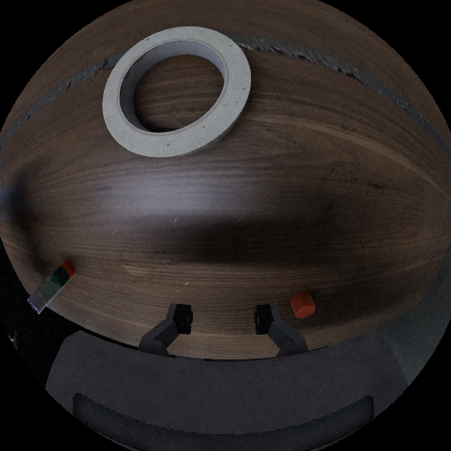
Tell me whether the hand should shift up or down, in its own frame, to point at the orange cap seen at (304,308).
Down
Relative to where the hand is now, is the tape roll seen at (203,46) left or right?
Left
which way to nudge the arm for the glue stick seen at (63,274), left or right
Left
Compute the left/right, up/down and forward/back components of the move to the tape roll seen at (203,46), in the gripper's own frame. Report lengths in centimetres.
1.5 cm to the left; 19.3 cm up; 3.7 cm forward
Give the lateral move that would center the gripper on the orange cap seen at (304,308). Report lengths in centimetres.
9.4 cm to the right
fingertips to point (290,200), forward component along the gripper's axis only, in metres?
0.057 m
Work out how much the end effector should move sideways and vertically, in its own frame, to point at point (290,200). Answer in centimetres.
5.8 cm to the right; 6.7 cm up
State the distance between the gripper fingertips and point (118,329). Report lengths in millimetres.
274 mm
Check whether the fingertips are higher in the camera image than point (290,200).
No
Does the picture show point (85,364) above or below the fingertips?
Below
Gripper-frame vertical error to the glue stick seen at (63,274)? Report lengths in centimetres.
2.3 cm down
